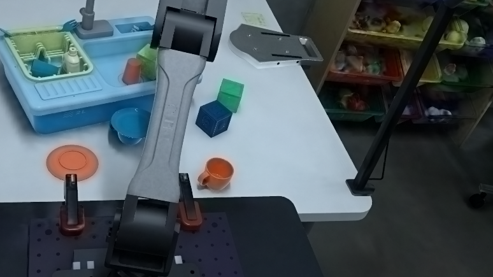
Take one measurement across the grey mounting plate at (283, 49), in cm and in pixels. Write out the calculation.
Real size ≈ 28.5 cm
Edge pixels: (228, 41), (322, 60)
Size in pixels = √((322 − 228)² + (60 − 41)²) = 96 px
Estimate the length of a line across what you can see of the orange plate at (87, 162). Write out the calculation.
Real size ≈ 9.7 cm
Edge pixels: (46, 161), (98, 164)
Size in pixels = √((98 − 46)² + (164 − 161)²) = 52 px
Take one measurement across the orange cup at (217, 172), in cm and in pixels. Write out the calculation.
Real size ≈ 6.6 cm
Edge pixels: (209, 187), (225, 159)
Size in pixels = √((225 − 209)² + (187 − 159)²) = 32 px
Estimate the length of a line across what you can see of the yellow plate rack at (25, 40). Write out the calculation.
Real size ≈ 14.0 cm
Edge pixels: (14, 57), (80, 48)
Size in pixels = √((80 − 14)² + (57 − 48)²) = 67 px
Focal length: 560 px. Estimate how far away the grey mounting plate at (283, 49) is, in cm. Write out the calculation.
Depth = focal length × real size / size in pixels = 560 × 28.5 / 96 = 166.2 cm
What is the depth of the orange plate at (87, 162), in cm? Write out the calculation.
Depth = focal length × real size / size in pixels = 560 × 9.7 / 52 = 104.5 cm
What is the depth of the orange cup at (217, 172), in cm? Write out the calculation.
Depth = focal length × real size / size in pixels = 560 × 6.6 / 32 = 115.5 cm
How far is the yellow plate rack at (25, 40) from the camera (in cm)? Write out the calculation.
Depth = focal length × real size / size in pixels = 560 × 14.0 / 67 = 117.0 cm
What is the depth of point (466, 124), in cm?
266.8
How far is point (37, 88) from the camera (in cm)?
109.4
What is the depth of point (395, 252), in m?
2.048
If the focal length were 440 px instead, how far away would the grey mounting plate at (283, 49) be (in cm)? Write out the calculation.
Depth = focal length × real size / size in pixels = 440 × 28.5 / 96 = 130.6 cm
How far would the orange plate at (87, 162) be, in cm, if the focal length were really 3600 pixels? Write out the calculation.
Depth = focal length × real size / size in pixels = 3600 × 9.7 / 52 = 671.5 cm
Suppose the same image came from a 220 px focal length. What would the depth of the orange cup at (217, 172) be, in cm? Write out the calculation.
Depth = focal length × real size / size in pixels = 220 × 6.6 / 32 = 45.4 cm
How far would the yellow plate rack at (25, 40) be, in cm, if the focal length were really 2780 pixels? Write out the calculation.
Depth = focal length × real size / size in pixels = 2780 × 14.0 / 67 = 580.9 cm
